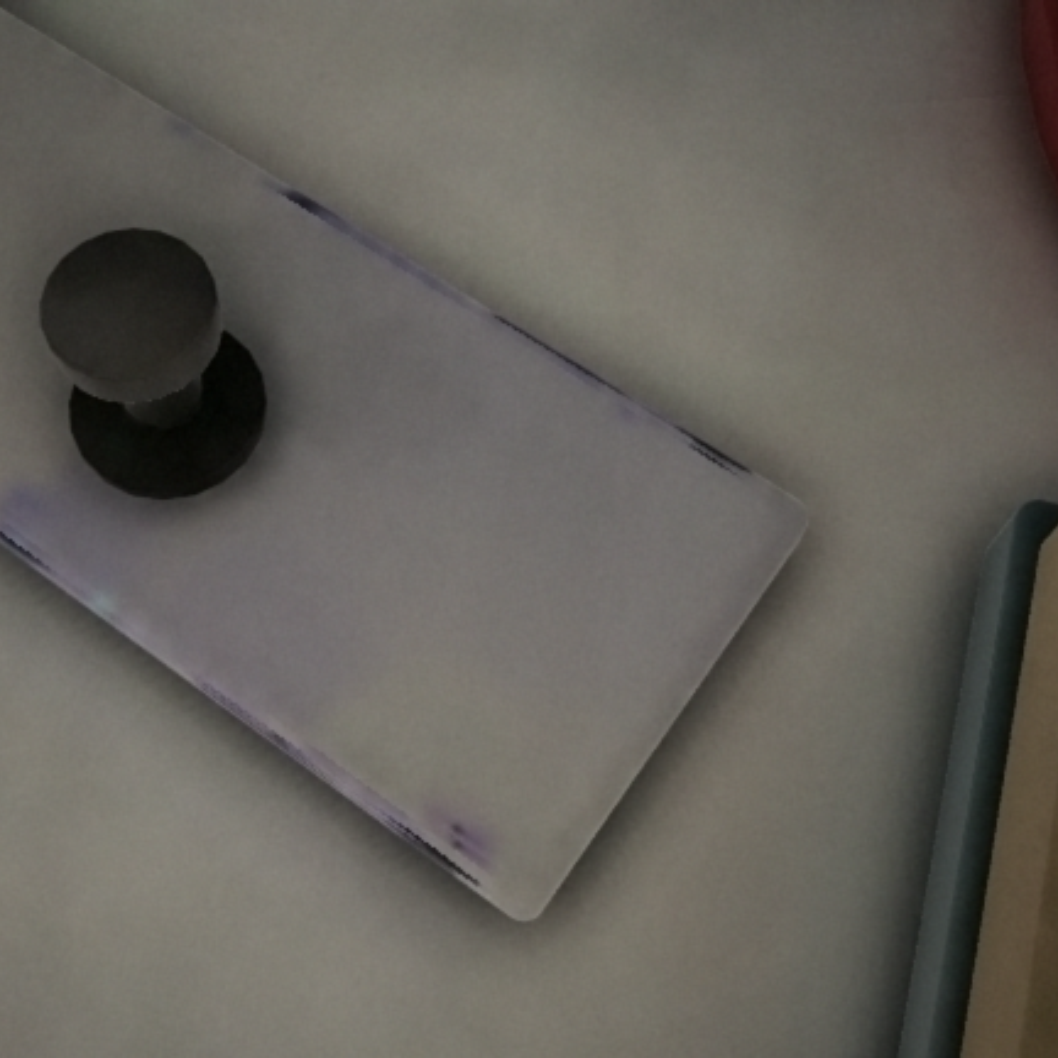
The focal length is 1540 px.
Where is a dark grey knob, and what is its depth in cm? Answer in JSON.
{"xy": [133, 339], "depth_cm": 13.4}
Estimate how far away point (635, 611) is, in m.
0.15
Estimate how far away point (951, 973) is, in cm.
12.9
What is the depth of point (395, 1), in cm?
18.9
